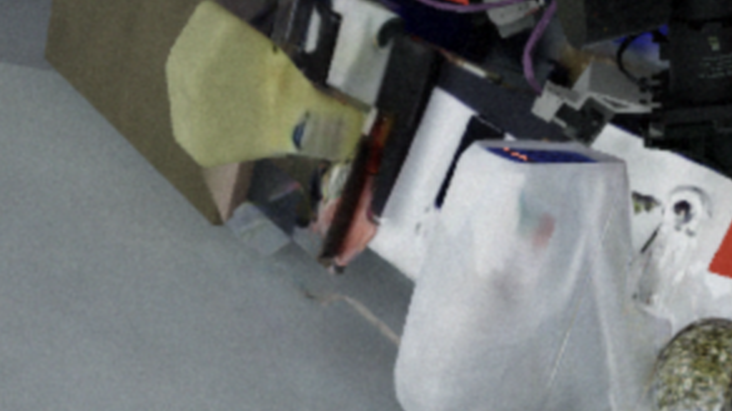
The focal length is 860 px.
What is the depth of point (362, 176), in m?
1.593
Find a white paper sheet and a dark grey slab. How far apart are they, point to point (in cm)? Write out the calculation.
White paper sheet: at (399, 246), depth ≈ 154.9 cm
Dark grey slab: at (412, 83), depth ≈ 147.5 cm
Difference across the image ≈ 27.6 cm
Depth difference = 154.9 − 147.5 = 7.4 cm
Total distance = √(difference across the image² + depth difference²) = √(27.6² + 7.4²) = 28.6 cm
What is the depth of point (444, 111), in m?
1.451
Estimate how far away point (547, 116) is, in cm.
61.3
